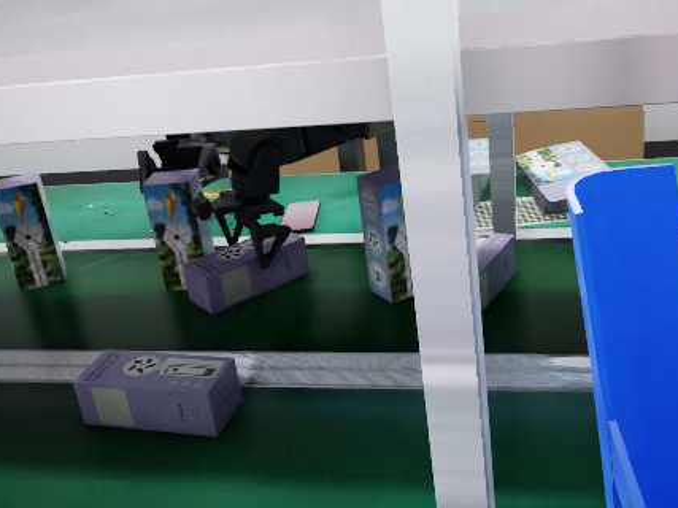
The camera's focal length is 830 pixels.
Query: Distance of the blue plastic panel near (662, 411) from the lens?
Options: 50.3 cm | 30.9 cm
Result: 50.3 cm
Query: Say the depth of the lilac box near (219, 291).
Options: 131.4 cm | 74.7 cm | 42.5 cm
Result: 131.4 cm
Query: Give me the depth of the surface at (600, 96).
Options: 49.5 cm | 87.2 cm
Result: 49.5 cm
Query: How far does the surface at (8, 473) lie from the point of view of this shot?
Options: 35.5 cm | 169.3 cm | 59.8 cm | 100.6 cm
Result: 100.6 cm
Query: I need to know if the surface at (343, 242) is closer than 91 cm to the camera.
Options: No | Yes
Result: No
Query: Check whether the distance from the camera to the surface at (204, 246) is below 80 cm.
Options: Yes | No
Result: No
